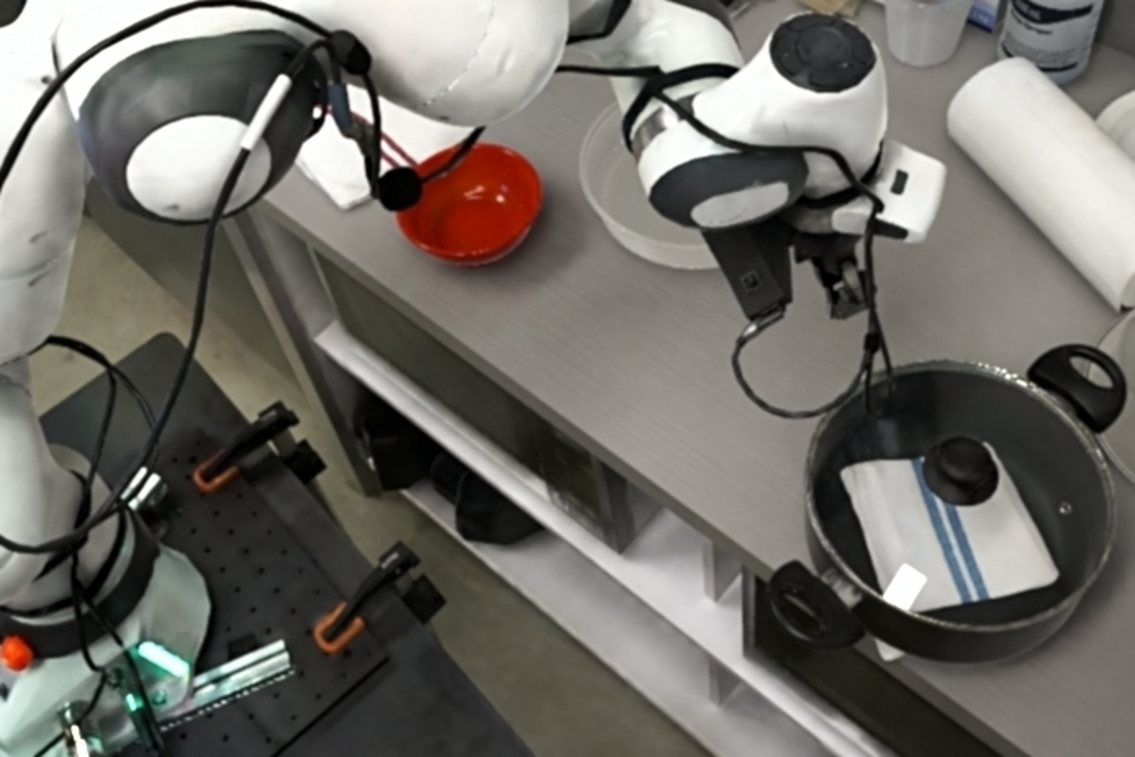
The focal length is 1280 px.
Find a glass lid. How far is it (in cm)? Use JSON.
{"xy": [960, 528], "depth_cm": 102.0}
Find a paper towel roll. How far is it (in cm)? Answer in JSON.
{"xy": [1039, 169], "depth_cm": 131.4}
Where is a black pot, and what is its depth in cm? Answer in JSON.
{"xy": [845, 623], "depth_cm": 100.7}
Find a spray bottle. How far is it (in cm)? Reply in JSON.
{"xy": [1053, 33], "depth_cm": 143.1}
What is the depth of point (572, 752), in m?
1.970
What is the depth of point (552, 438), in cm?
150.1
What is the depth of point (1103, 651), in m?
1.082
